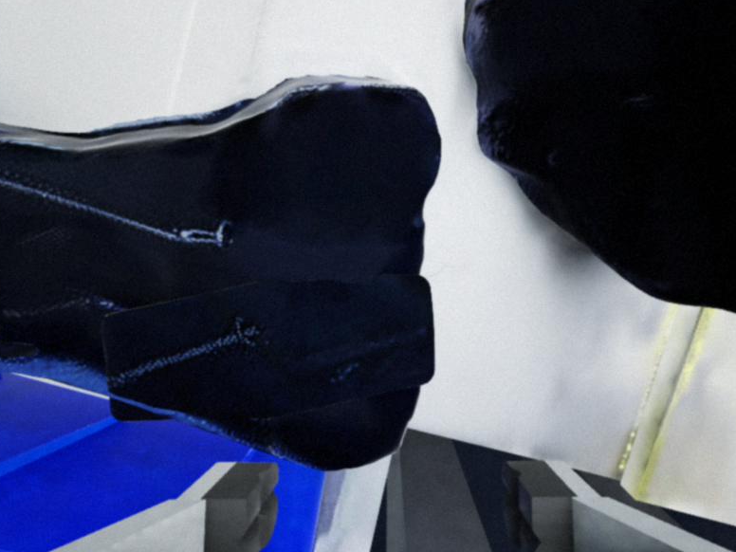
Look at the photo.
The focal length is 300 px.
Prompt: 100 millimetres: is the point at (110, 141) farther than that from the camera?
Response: Yes

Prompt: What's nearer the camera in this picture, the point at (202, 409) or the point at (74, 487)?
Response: The point at (74, 487)

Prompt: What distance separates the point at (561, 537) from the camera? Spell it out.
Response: Fifty-seven millimetres

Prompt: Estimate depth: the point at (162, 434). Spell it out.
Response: Three hundred thirty-three millimetres

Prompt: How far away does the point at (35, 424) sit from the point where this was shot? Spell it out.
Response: Three hundred seven millimetres

